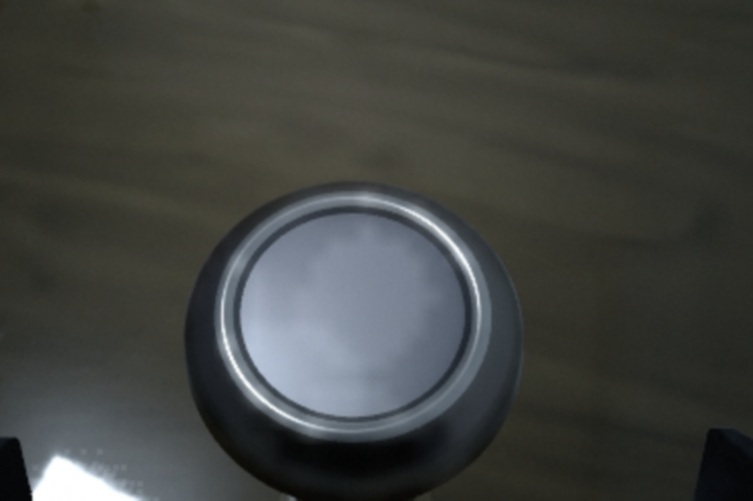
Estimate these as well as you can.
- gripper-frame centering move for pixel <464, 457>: 1.9 centimetres to the right, 2.0 centimetres down
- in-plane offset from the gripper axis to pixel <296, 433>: 0.9 centimetres to the left, 1.4 centimetres down
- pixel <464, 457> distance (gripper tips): 3.7 centimetres
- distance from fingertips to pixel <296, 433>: 2.9 centimetres
